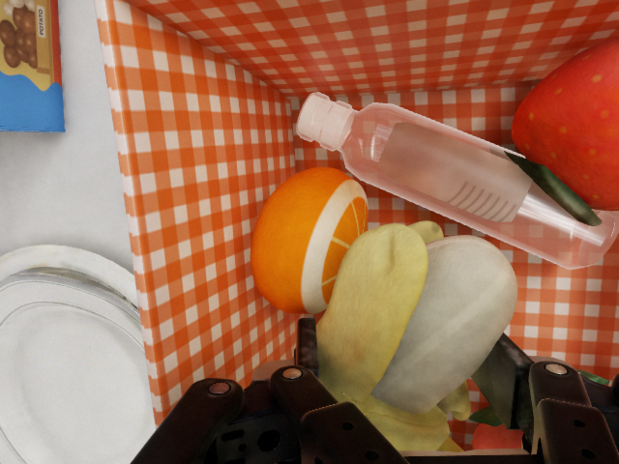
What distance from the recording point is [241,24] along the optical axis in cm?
12.4

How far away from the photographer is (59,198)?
24.4 centimetres

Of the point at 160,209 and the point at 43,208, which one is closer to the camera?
the point at 160,209

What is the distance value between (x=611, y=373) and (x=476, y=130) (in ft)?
0.374

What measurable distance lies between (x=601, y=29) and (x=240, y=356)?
0.155 metres

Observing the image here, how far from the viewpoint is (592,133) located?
123mm

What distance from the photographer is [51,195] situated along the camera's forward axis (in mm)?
245

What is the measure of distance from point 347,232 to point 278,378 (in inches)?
2.22

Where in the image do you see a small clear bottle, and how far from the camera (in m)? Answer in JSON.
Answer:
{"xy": [498, 208], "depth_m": 0.150}

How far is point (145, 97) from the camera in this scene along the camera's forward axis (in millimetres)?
117

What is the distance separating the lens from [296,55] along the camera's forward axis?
14.4cm

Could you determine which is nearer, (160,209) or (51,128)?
(160,209)

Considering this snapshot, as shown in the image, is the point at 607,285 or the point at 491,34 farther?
the point at 607,285

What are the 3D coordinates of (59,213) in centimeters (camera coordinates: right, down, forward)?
(-13.9, -1.1, 24.6)

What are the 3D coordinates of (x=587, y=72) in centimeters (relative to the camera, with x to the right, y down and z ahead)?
(7.7, -4.4, 12.2)

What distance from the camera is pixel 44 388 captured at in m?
0.271

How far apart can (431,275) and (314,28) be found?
79 millimetres

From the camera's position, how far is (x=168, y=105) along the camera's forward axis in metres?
0.125
